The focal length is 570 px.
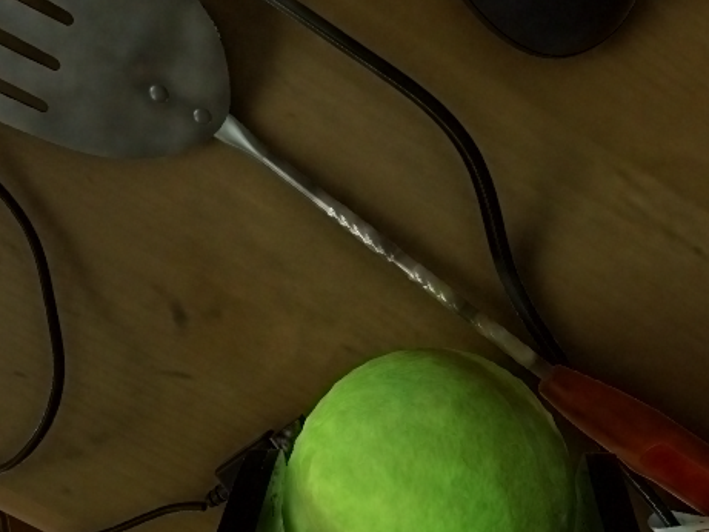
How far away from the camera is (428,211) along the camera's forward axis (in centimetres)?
16.1

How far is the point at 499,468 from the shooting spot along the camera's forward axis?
9.3 centimetres

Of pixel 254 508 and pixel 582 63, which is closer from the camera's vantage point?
pixel 254 508

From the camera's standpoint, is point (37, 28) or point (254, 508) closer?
point (254, 508)

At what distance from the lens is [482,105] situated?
0.514 ft

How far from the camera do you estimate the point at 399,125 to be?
0.525ft

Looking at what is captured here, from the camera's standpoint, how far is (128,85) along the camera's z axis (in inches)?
6.20

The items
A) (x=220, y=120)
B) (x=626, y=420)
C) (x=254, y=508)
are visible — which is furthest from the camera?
(x=220, y=120)

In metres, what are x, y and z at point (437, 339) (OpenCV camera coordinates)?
(0.025, 0.022, 0.163)

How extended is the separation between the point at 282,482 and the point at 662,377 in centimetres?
11.3

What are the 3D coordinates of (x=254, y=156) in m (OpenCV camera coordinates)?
(-0.026, -0.029, 0.162)

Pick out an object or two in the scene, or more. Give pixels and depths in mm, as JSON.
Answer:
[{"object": "yellow tennis ball", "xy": [480, 526], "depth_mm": 89}, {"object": "orange handled spatula", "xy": [125, 25], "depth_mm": 150}]

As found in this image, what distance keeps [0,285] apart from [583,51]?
17.6 cm

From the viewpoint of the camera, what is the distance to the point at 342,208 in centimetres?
15.7

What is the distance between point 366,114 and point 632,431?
11.2cm

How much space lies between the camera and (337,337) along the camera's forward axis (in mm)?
167

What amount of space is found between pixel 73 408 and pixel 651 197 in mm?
179

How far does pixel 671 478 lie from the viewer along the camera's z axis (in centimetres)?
14.1
